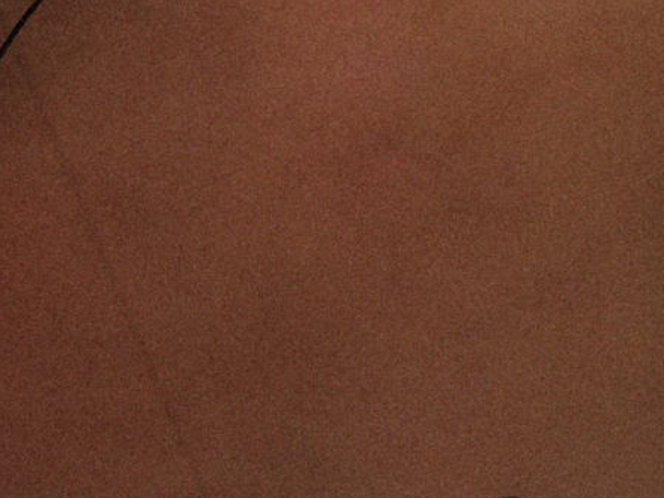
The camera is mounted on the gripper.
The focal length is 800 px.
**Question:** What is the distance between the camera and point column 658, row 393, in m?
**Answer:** 1.197 metres

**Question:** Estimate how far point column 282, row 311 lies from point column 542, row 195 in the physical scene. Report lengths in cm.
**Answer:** 36.8 centimetres

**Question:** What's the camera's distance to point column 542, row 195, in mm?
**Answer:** 1037 millimetres

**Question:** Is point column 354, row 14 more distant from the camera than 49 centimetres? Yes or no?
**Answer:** yes

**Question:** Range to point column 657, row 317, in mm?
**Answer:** 1146 millimetres

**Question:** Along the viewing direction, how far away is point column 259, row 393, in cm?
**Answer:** 105.6 centimetres

